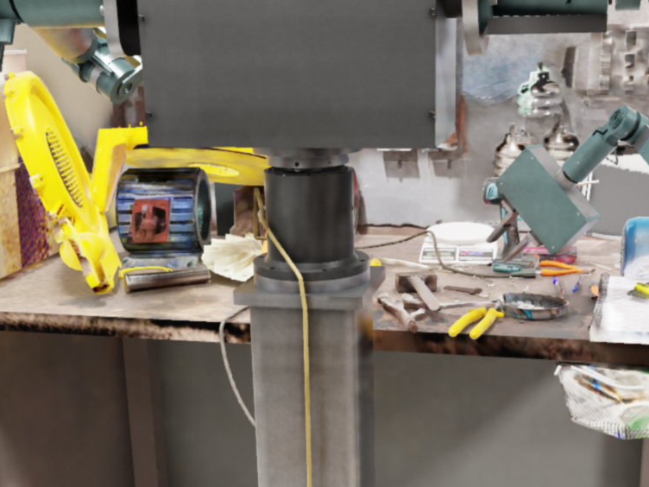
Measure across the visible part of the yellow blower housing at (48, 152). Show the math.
Actual span ≈ 40.1 cm
Endpoints: (17, 73), (105, 293)
Span in the image = √((105 − 17)² + (293 − 73)²) = 237 px
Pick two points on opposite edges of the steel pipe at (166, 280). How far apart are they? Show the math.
Actual span ≈ 15.7 cm
Endpoints: (123, 284), (210, 277)
Span in the image = √((210 − 123)² + (284 − 277)²) = 87 px
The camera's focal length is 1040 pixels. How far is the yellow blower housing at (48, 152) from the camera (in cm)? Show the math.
Depth = focal length × actual span / span in the image = 1040 × 40.1 / 237 = 176.0 cm
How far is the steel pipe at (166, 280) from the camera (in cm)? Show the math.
Depth = focal length × actual span / span in the image = 1040 × 15.7 / 87 = 187.7 cm
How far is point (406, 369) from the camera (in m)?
2.353
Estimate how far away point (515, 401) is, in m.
2.318
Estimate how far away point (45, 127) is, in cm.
182.1
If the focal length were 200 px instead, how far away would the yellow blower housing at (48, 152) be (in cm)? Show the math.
Depth = focal length × actual span / span in the image = 200 × 40.1 / 237 = 33.8 cm
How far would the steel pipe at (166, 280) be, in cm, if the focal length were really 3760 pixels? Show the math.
Depth = focal length × actual span / span in the image = 3760 × 15.7 / 87 = 678.5 cm
